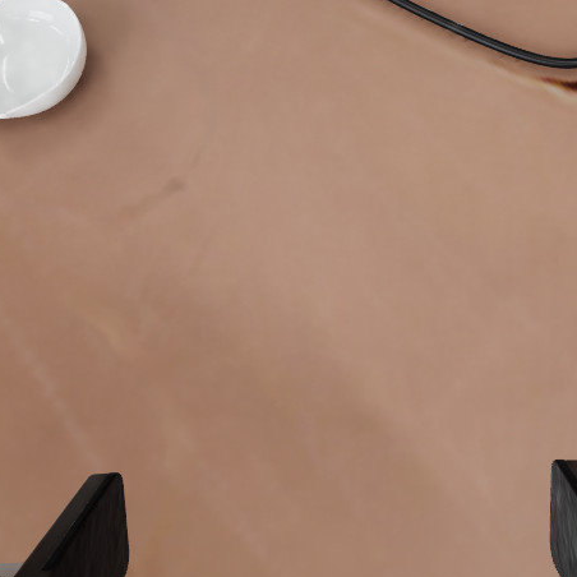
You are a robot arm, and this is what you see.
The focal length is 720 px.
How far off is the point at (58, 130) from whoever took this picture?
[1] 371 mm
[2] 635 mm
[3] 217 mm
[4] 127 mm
[1] 371 mm
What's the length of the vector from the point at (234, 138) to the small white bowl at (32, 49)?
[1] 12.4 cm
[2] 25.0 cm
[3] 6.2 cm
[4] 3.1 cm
[1] 12.4 cm
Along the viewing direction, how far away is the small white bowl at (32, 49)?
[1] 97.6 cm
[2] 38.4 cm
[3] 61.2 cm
[2] 38.4 cm
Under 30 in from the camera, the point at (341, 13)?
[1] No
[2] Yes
[2] Yes
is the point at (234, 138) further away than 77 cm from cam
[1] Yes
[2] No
[2] No
